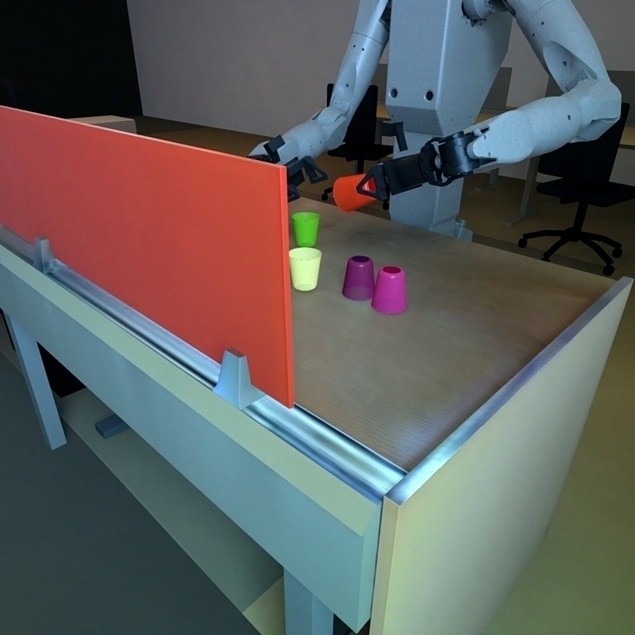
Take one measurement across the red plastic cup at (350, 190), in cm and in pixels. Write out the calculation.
Actual size: about 7.1 cm
Endpoints: (345, 176), (358, 207)
Size in the image = sqrt((358 - 345)^2 + (207 - 176)^2) = 34 px
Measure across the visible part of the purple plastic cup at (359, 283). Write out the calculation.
Actual size: about 10.1 cm
Endpoints: (356, 300), (364, 256)
Size in the image = sqrt((364 - 356)^2 + (300 - 256)^2) = 45 px
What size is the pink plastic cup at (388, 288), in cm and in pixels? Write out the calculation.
Actual size: about 10.0 cm
Endpoints: (388, 266), (388, 313)
Size in the image = 313 - 266 = 47 px
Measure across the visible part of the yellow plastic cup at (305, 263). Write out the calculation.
Actual size: about 10.5 cm
Endpoints: (305, 247), (305, 290)
Size in the image = 290 - 247 = 43 px
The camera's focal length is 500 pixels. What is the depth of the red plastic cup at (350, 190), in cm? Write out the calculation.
Depth = focal length * actual size / size in the image = 500 * 7.1 / 34 = 104.4 cm
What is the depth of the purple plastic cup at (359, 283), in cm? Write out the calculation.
Depth = focal length * actual size / size in the image = 500 * 10.1 / 45 = 112.2 cm
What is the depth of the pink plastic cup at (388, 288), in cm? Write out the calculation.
Depth = focal length * actual size / size in the image = 500 * 10.0 / 47 = 106.4 cm
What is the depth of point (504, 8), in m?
1.298
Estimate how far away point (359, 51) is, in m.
1.512
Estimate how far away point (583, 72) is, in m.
1.109
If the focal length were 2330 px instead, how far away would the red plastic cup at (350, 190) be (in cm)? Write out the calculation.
Depth = focal length * actual size / size in the image = 2330 * 7.1 / 34 = 486.6 cm
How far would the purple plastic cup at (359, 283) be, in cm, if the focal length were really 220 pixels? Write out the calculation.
Depth = focal length * actual size / size in the image = 220 * 10.1 / 45 = 49.4 cm
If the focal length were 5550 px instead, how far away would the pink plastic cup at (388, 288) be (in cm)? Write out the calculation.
Depth = focal length * actual size / size in the image = 5550 * 10.0 / 47 = 1180.9 cm
